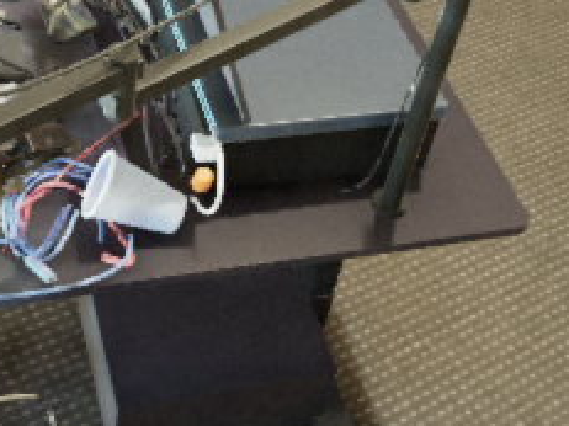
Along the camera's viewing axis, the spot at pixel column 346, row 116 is 4 feet out.
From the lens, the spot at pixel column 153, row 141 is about 5 feet away.
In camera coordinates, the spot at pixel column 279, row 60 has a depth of 5 feet.
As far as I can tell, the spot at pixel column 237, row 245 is 4 feet from the camera.
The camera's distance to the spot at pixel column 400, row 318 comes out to 7 feet.
